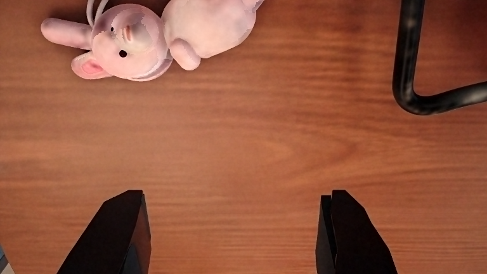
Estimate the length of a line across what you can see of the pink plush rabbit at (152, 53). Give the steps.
Actual size ≈ 2.9 cm
Opposite edges: (152, 11), (152, 79)
Apparent size = 79 − 11 = 68 px
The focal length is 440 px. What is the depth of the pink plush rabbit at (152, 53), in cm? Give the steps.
Depth = focal length × actual size ÷ apparent size = 440 × 2.9 ÷ 68 = 18.8 cm
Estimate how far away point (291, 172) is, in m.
0.254
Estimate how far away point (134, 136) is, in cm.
24.1
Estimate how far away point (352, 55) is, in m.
0.214
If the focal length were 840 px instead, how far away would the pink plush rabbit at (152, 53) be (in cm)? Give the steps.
Depth = focal length × actual size ÷ apparent size = 840 × 2.9 ÷ 68 = 35.8 cm
